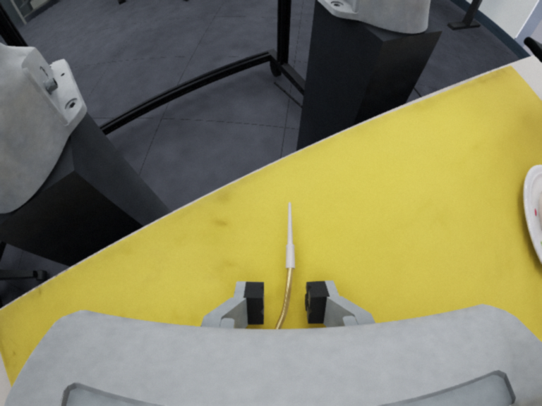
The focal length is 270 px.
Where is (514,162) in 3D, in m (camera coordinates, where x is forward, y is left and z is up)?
(0.196, -0.245, 0.041)

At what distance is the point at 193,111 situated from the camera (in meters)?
1.23

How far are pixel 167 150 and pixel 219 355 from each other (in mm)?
1188

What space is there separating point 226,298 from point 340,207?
9.4cm

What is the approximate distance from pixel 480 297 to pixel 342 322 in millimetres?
132

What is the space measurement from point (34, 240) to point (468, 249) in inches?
16.93

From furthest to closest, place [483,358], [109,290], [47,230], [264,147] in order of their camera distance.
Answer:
[264,147], [47,230], [109,290], [483,358]

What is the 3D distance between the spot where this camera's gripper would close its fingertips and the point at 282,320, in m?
0.02

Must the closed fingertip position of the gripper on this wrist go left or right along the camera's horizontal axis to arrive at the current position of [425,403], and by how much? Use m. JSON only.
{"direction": "right", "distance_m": 0.038}

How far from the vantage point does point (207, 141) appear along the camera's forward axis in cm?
115.8

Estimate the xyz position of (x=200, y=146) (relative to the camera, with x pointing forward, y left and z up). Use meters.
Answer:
(1.147, 0.305, 0.244)

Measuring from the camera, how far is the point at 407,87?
405 millimetres

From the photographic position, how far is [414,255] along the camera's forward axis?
16.5 cm

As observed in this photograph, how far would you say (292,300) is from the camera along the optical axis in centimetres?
15.6

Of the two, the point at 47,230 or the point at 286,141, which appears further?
the point at 286,141

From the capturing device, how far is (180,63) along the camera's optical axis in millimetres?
1378

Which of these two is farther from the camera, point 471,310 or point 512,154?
point 512,154

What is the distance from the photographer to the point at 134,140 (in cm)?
117.1

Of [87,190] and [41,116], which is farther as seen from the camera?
[87,190]

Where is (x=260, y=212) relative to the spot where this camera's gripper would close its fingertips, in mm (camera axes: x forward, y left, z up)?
(32, 15, 42)

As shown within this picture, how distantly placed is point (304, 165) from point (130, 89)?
4.989 ft

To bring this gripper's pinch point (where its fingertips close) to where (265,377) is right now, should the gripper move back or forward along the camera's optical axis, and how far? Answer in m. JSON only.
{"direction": "back", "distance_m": 0.075}

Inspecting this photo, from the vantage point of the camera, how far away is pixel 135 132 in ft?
3.90

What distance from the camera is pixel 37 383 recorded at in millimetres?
51

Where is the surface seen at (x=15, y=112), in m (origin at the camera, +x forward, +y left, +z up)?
(0.149, 0.213, 0.076)

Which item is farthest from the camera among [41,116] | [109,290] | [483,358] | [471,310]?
[41,116]

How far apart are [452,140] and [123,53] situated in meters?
1.95
